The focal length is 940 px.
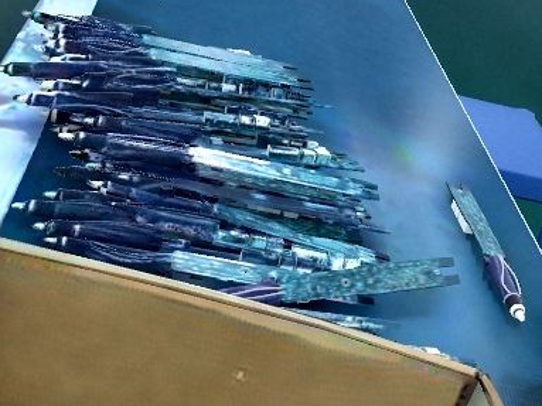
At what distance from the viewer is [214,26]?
0.766 m

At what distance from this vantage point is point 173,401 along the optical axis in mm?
311

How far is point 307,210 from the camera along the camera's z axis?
47.6 cm

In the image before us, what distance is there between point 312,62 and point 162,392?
1.559 feet

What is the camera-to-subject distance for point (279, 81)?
1.809 ft

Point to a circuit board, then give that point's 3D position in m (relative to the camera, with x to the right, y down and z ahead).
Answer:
[38, 98], at (-0.112, -0.051, 0.466)

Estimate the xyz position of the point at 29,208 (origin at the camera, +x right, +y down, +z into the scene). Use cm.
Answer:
(-11.0, 0.3, 44.0)

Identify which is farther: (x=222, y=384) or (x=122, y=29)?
(x=122, y=29)

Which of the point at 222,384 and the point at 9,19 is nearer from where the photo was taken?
the point at 222,384

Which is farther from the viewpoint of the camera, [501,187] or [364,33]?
[364,33]

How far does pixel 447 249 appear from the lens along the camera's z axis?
0.525 meters

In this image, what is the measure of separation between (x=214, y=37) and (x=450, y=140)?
0.669 feet

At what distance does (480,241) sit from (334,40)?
342 millimetres

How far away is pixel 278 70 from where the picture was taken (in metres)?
0.580

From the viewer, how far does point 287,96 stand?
537mm

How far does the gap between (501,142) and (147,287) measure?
4.248 feet

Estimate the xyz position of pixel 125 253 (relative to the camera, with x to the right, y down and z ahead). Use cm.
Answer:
(-6.4, 2.3, 42.2)

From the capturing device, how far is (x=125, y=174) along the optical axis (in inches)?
18.05
